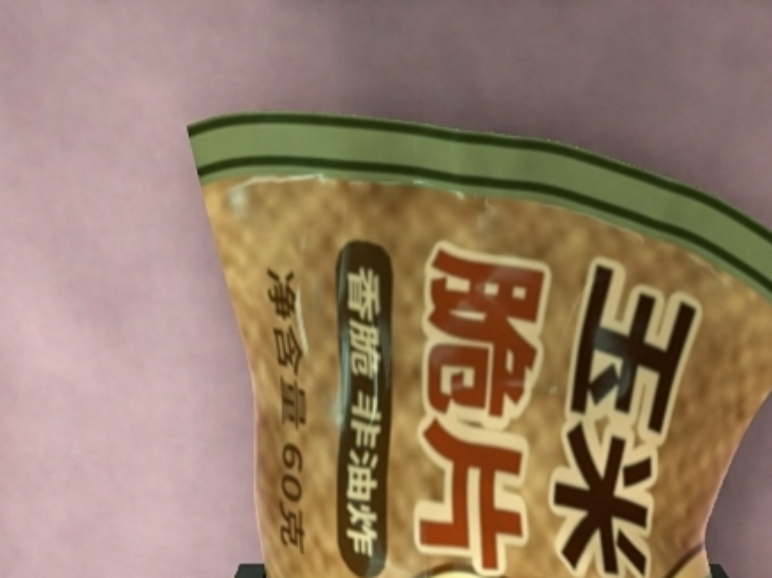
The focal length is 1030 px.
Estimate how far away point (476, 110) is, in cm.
19.3
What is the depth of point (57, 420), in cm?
22.1
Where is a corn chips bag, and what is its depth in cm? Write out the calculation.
Pixel: (564, 450)
Edge pixels: (253, 393), (768, 393)
Span in pixels = 768 − 253 = 515 px
True span ≈ 8.3 cm
Depth = focal length × true span ÷ span in pixels = 1030 × 8.3 ÷ 515 = 16.6 cm
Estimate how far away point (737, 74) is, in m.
0.19
